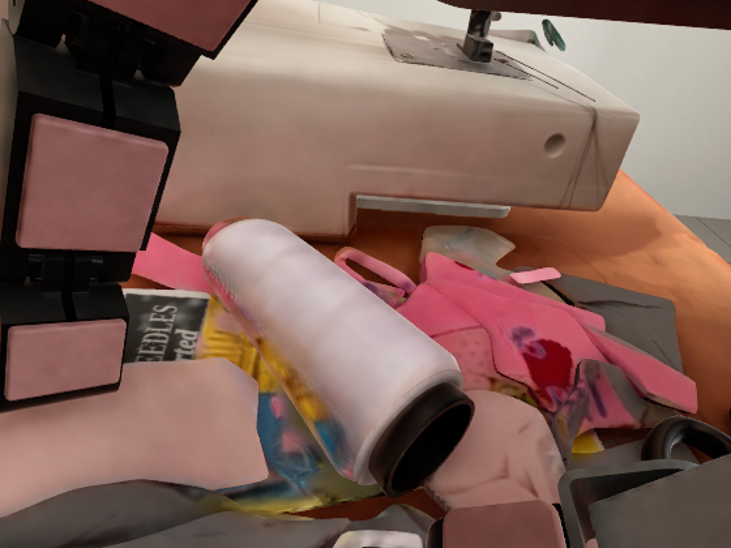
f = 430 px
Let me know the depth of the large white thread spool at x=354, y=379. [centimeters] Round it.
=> 11 cm
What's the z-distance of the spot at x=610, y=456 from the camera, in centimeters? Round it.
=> 14 cm
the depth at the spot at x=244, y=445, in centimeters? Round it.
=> 13 cm
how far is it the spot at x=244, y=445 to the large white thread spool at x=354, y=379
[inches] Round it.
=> 2 in
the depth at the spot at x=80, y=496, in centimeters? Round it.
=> 11 cm
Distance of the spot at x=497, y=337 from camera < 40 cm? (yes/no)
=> yes
